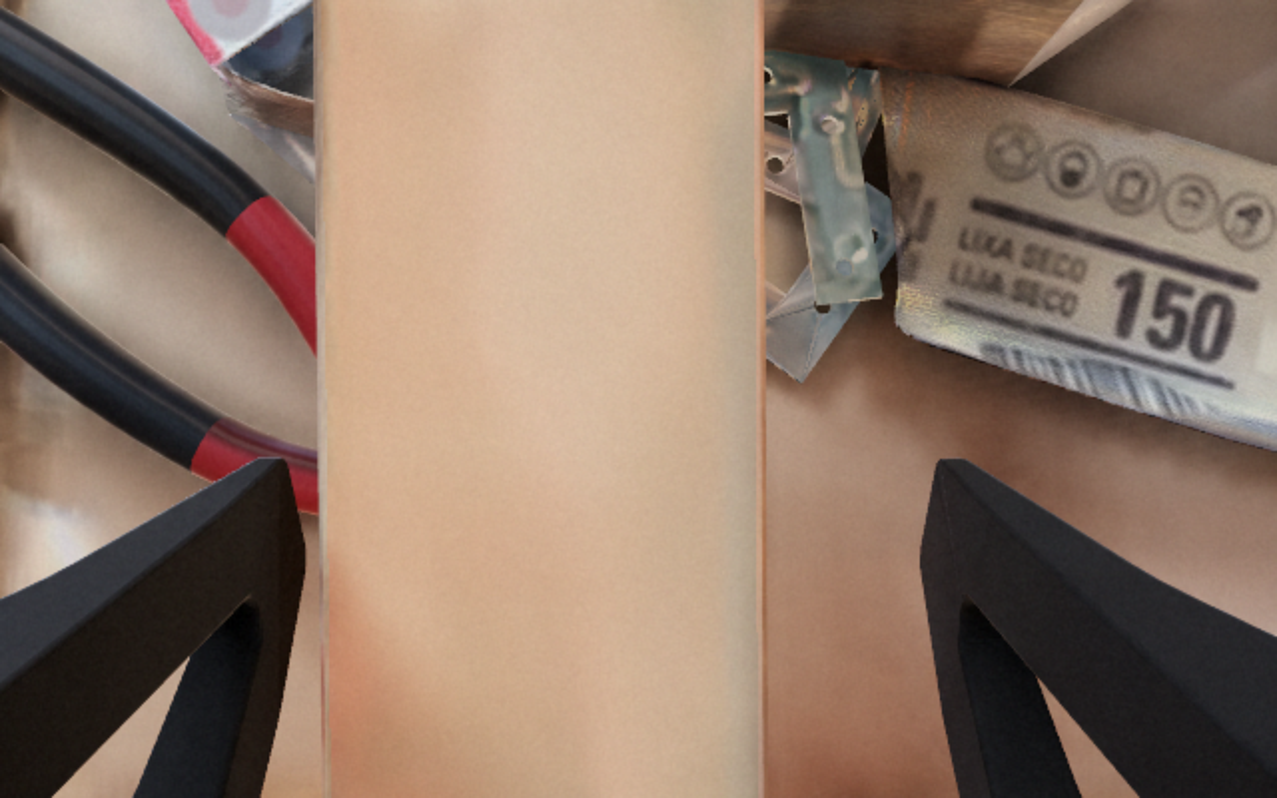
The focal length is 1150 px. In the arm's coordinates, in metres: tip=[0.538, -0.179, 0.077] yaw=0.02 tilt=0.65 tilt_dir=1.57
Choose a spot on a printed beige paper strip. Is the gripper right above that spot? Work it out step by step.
Printed beige paper strip: at (1004, 182)
Where the gripper would land: (613, 505)
Offset right in the picture ≈ 0.076 m
Offset up in the picture ≈ 0.058 m
Picture right, in the arm's axes = (cos(yaw), sin(yaw)) = (cos(0.02), sin(0.02)) = (1.000, 0.020)
Picture up, in the arm's axes = (-sin(yaw), cos(yaw)) = (-0.020, 1.000)
Move = offset right · picture right + offset up · picture up = 0.076 · (1.000, 0.020) + 0.058 · (-0.020, 1.000) = (0.075, 0.060) m
New position = tip + move = (0.538, -0.179) + (0.075, 0.060) = (0.613, -0.119) m
Distance to move = √(0.075² + 0.060²) = 0.096 m
Lined up (within 0.02 m)? 0.096 ≥ 0.02, so no
